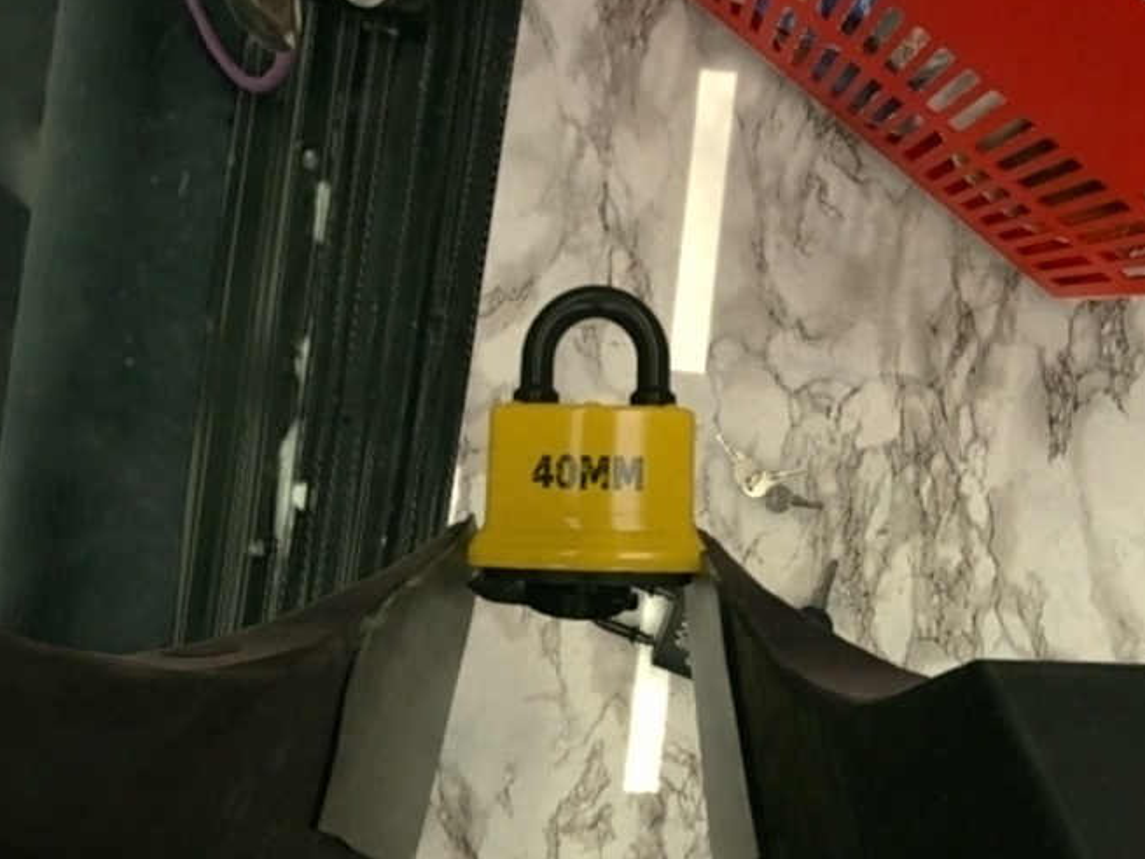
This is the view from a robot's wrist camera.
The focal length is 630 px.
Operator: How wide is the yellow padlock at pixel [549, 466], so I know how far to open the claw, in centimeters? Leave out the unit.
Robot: 4.3
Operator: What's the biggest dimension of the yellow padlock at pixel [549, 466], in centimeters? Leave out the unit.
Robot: 7.1
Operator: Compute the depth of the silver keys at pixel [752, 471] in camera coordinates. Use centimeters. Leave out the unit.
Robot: 39.4
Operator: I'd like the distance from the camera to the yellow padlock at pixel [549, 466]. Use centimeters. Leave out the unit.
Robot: 12.7
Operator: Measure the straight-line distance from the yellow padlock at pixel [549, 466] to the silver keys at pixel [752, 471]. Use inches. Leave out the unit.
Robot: 11.3
